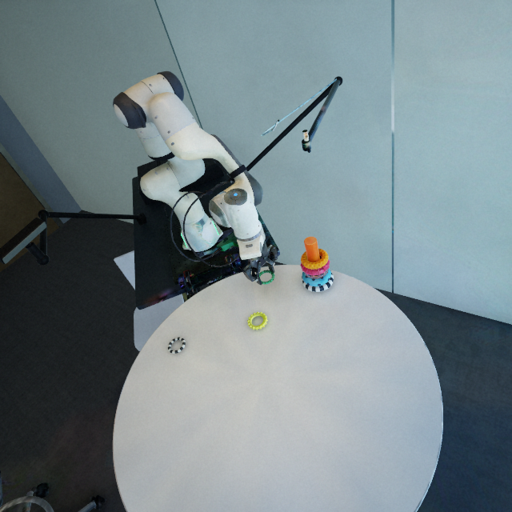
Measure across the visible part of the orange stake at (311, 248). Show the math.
Actual size ~ 8.5 cm
Opposite edges: (309, 236), (314, 262)
Size in pixels = sqrt((314 - 309)**2 + (262 - 236)**2) = 26 px
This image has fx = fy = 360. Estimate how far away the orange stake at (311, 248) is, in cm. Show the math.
Depth = focal length * actual size / size in pixels = 360 * 8.5 / 26 = 117.7 cm
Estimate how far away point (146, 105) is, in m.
1.015
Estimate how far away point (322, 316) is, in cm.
113.1
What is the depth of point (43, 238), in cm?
124.9
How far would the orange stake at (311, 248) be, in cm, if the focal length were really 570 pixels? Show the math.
Depth = focal length * actual size / size in pixels = 570 * 8.5 / 26 = 186.3 cm
